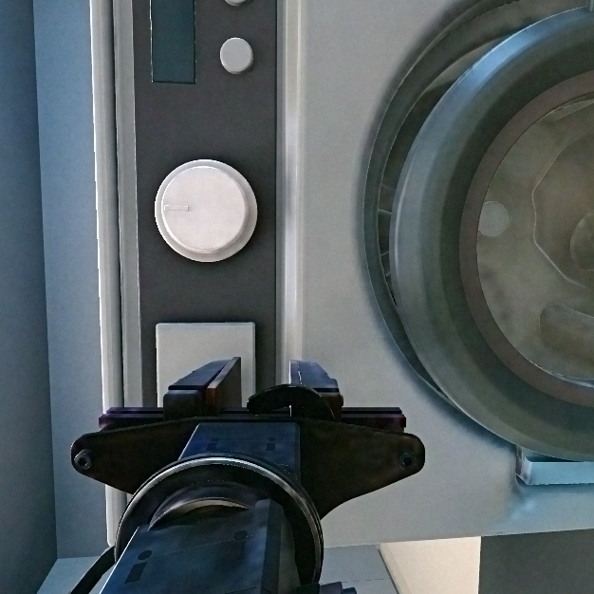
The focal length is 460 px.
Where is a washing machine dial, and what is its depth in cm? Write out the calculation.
Position in the image: (212, 191)
Edges: (154, 210), (257, 210)
Apparent size = 257 - 154 = 103 px
Actual size ≈ 5.0 cm
Depth = focal length * actual size / apparent size = 460 * 5.0 / 103 = 22.3 cm
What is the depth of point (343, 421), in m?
0.15
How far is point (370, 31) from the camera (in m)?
0.22
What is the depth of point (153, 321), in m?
0.24
